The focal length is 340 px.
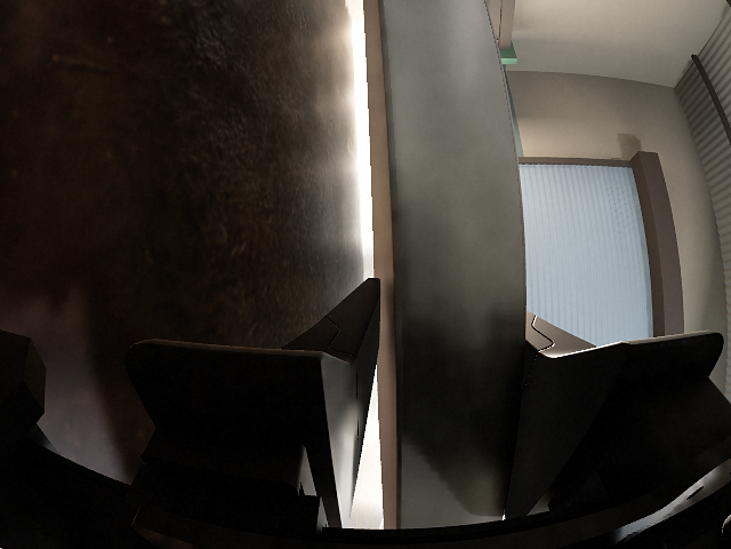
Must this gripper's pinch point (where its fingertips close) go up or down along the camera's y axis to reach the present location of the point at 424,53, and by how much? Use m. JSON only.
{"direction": "up", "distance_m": 0.051}

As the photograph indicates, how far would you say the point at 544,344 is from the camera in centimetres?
6.0

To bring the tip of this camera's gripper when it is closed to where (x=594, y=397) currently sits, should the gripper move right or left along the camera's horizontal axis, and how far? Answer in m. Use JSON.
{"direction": "right", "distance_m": 0.019}

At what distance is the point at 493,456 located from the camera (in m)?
0.063

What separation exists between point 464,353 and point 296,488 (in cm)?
3.9

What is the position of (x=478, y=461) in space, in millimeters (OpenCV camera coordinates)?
(24, 40, 63)

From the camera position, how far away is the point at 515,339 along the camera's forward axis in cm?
6.2

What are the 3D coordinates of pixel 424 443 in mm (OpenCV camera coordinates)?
(12, 33, 61)

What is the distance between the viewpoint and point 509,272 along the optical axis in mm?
61

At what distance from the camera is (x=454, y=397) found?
0.201 ft

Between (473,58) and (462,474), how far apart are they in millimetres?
88

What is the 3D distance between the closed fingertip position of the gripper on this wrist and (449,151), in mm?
59

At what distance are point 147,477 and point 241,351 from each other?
2.9 cm

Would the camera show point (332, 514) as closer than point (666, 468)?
No

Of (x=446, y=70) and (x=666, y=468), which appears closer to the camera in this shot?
(x=666, y=468)

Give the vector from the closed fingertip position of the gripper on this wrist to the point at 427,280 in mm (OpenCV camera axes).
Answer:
(-4, -5, -51)

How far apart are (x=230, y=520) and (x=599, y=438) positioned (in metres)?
0.057

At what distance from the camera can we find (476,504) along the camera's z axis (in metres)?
0.063

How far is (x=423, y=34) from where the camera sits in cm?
5.7

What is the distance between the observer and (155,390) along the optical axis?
0.039m

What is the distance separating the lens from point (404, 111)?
5.8cm

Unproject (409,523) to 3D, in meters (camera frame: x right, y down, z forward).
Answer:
(0.010, 0.056, 0.062)

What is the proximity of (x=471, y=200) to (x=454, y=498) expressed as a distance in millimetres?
63

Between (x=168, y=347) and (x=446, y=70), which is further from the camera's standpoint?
(x=446, y=70)
